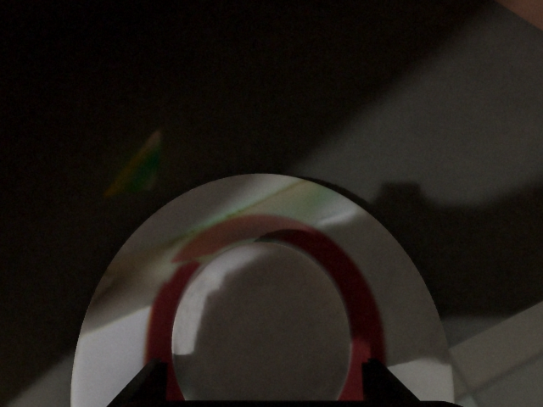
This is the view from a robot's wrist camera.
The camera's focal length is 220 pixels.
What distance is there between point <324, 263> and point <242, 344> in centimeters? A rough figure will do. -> around 7 centimeters
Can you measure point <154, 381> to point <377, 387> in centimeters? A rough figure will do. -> around 7 centimeters
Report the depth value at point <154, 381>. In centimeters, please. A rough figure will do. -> around 7 centimeters
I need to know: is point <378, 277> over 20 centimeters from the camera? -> no
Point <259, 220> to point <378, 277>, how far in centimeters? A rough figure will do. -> around 7 centimeters
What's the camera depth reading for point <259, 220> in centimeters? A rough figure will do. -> around 13 centimeters
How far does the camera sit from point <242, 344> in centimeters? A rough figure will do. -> around 8 centimeters
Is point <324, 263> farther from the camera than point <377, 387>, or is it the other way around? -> point <324, 263>
